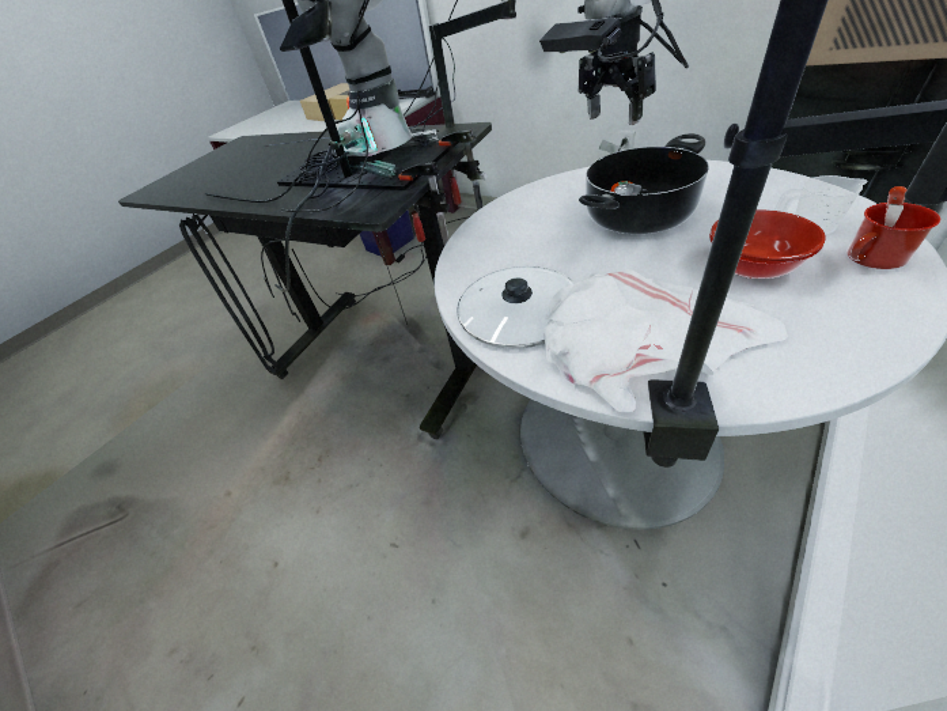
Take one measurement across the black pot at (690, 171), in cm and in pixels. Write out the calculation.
True size ~ 25.6 cm
Edge pixels: (585, 205), (707, 173)
Apparent size = sqrt((707 - 585)**2 + (205 - 173)**2) = 126 px
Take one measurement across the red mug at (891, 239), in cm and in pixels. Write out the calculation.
True size ~ 11.4 cm
Edge pixels: (878, 268), (907, 204)
Apparent size = sqrt((907 - 878)**2 + (268 - 204)**2) = 70 px
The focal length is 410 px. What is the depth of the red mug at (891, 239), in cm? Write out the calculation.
Depth = focal length * true size / apparent size = 410 * 11.4 / 70 = 66.8 cm
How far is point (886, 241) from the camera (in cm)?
67.7
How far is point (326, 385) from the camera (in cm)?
184.7
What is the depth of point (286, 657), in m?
1.116
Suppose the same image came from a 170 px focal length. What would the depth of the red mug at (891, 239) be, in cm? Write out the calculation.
Depth = focal length * true size / apparent size = 170 * 11.4 / 70 = 27.7 cm
